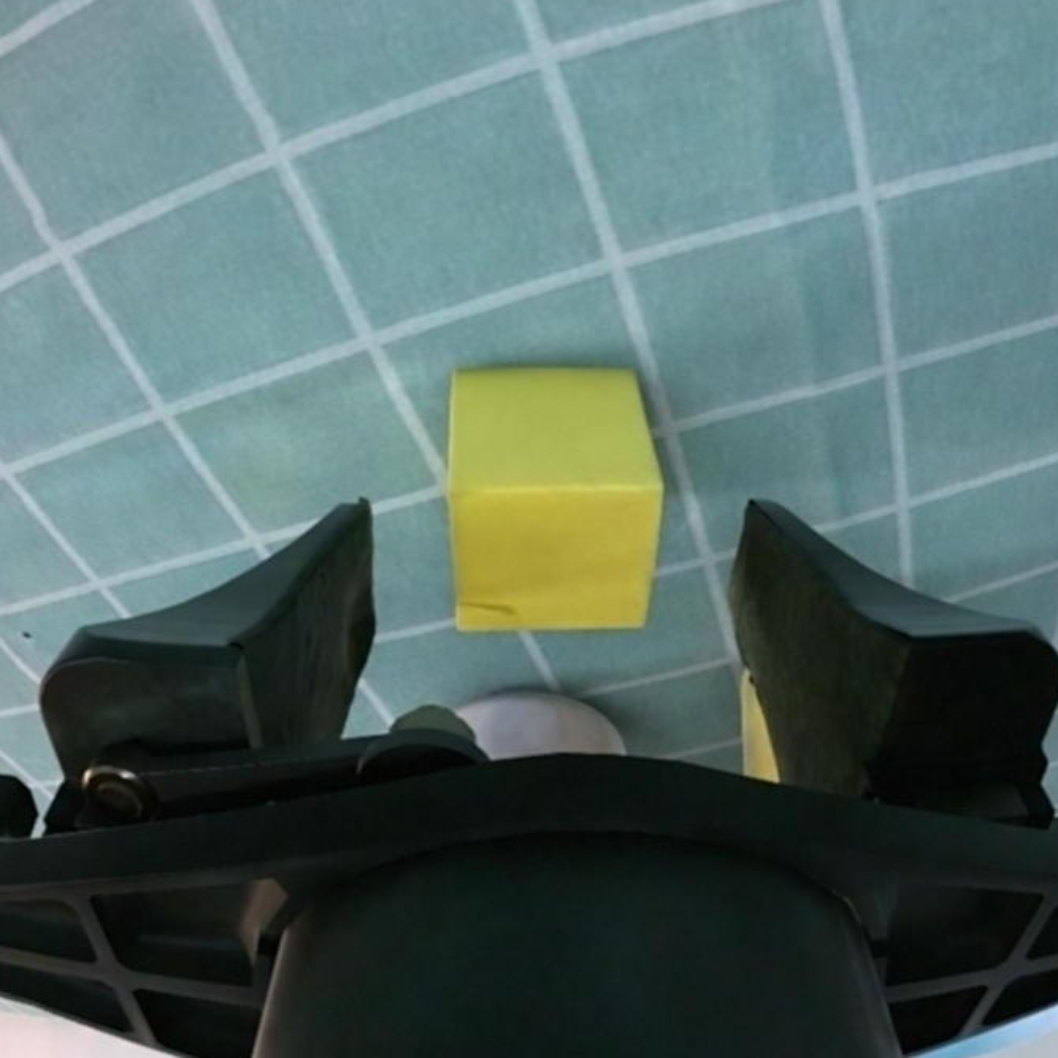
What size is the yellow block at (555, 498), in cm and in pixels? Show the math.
Actual size ≈ 4.8 cm
Opposite edges: (555, 368), (555, 629)
Apparent size = 629 - 368 = 261 px
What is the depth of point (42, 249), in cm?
15.1
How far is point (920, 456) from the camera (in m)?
0.185
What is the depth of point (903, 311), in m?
0.162
